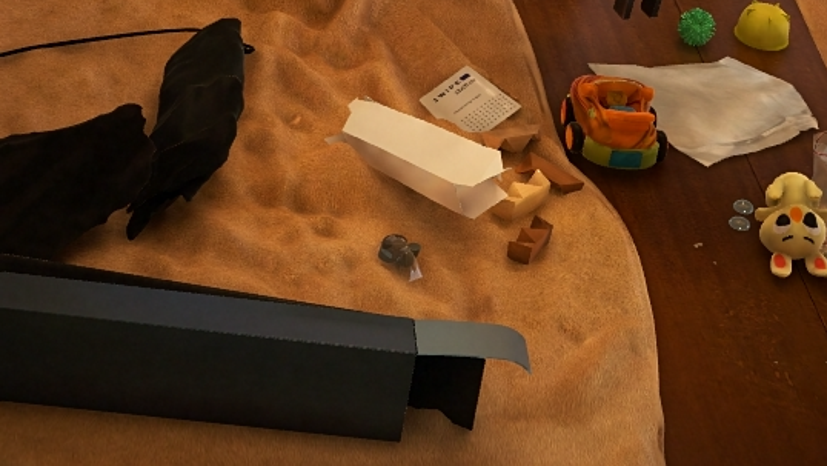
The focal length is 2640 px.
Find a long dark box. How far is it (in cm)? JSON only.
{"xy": [286, 368], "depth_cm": 203.1}
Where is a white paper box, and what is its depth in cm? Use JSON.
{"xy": [449, 185], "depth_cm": 231.4}
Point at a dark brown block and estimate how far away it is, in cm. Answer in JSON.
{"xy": [521, 248], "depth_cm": 232.7}
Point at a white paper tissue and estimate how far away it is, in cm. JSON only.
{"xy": [697, 97], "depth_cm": 267.6}
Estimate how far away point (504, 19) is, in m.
2.732
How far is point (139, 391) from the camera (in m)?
2.025
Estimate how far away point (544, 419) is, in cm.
213.7
